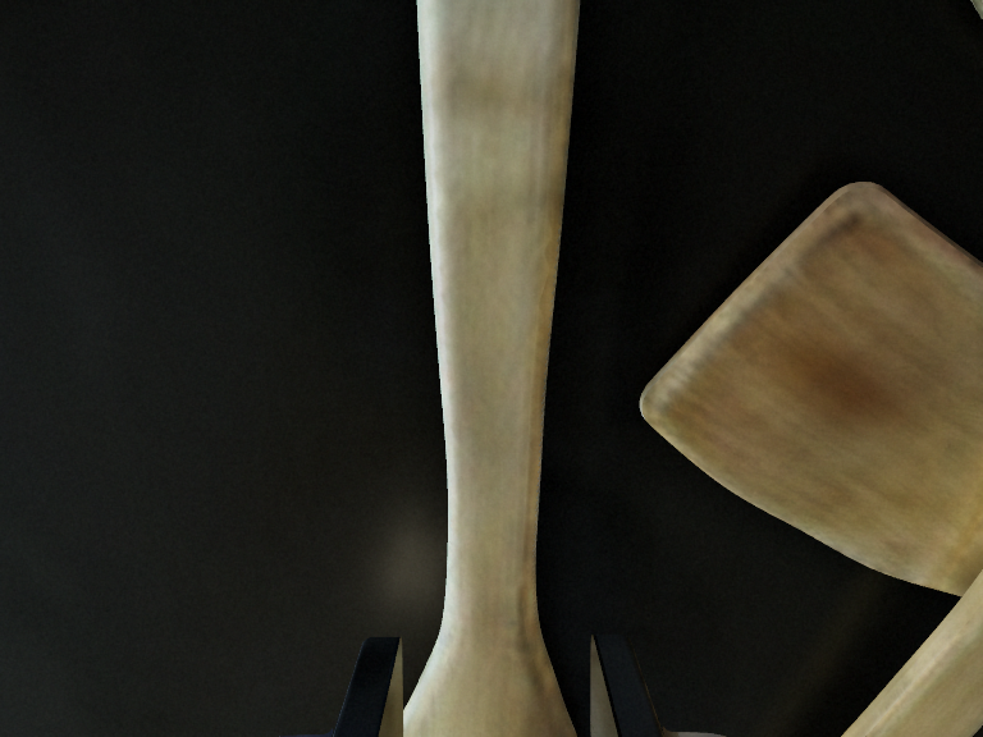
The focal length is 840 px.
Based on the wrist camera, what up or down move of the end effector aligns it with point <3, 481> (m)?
Target offset 0.030 meters up.
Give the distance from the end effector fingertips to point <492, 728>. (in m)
About 0.055 meters.
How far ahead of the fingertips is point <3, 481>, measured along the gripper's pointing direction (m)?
0.027 meters or so.
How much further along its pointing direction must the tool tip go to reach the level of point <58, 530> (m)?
Close to 0.032 meters.
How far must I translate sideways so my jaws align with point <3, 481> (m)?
Close to 0.102 meters to the left.
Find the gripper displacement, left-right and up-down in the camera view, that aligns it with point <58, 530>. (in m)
Needs 0.094 meters to the left and 0.018 meters up to point at point <58, 530>.
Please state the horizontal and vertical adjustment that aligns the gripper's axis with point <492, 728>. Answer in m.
The sideways and vertical offset from the gripper's axis to point <492, 728> is 0.001 meters to the left and 0.034 meters down.
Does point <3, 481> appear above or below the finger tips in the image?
Point <3, 481> appears above the finger tips in the image.
